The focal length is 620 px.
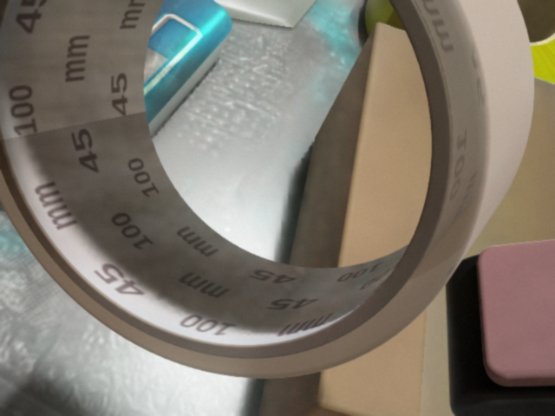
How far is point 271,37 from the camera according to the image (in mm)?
350

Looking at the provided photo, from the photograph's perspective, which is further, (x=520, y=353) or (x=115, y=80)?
(x=115, y=80)

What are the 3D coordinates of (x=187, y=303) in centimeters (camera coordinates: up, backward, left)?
(-1.9, -12.3, 1.8)

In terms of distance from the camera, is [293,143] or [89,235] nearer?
[89,235]

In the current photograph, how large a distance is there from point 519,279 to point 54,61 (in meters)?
0.09

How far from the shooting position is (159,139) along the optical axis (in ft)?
0.98

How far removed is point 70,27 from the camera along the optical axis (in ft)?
0.39

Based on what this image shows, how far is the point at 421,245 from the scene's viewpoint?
0.09 meters

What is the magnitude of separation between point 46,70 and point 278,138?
20.3 cm

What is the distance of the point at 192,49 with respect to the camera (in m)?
0.30

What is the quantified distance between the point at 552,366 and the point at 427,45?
0.148 feet

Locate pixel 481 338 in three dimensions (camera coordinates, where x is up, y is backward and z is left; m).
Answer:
(-0.019, -0.089, -0.029)

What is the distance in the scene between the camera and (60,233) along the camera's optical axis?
120mm

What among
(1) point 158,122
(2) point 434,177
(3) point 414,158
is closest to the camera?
(2) point 434,177

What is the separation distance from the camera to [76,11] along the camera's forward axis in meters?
0.12

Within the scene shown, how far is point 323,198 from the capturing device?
247 millimetres

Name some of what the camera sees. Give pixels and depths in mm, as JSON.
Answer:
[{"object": "whitish tape roll", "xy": [101, 191], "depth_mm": 133}]

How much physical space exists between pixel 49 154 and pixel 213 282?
0.04m
